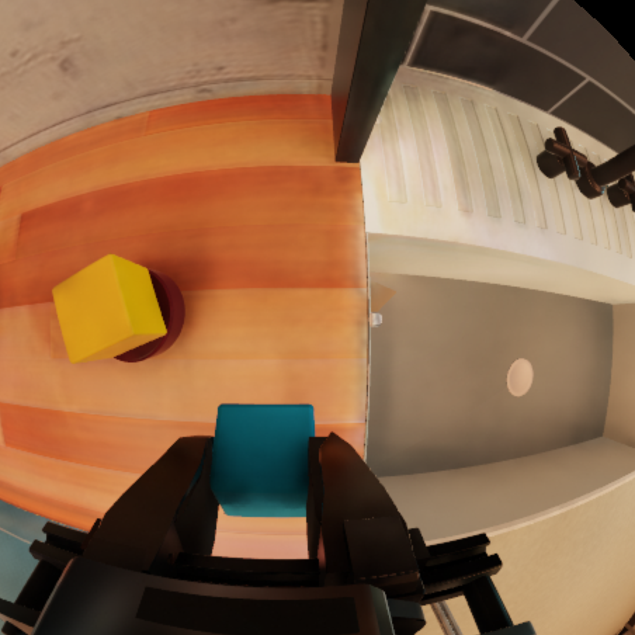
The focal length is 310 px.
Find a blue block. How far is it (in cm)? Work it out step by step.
Pixel: (270, 460)
Opposite edges: (212, 458), (307, 461)
Size in the image = sqrt((307 - 212)^2 + (461 - 458)^2) = 95 px
Physical size ≈ 2.6 cm
Distance = focal length * physical size / size in the image = 310 * 2.6 / 95 = 8.5 cm
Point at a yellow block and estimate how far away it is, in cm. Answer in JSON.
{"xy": [89, 298], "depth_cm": 8.9}
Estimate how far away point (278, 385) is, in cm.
13.5
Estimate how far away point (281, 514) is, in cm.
9.1
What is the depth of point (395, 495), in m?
0.200
